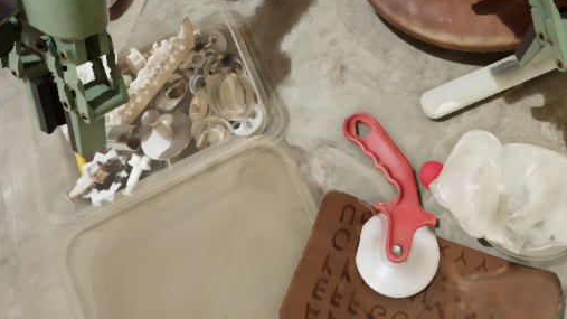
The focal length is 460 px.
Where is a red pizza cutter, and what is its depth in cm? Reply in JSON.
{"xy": [388, 269], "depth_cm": 38.4}
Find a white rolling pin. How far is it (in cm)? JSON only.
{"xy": [447, 93], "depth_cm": 42.0}
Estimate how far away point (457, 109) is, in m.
0.427
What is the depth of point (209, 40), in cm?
50.3
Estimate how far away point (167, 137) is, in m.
0.458
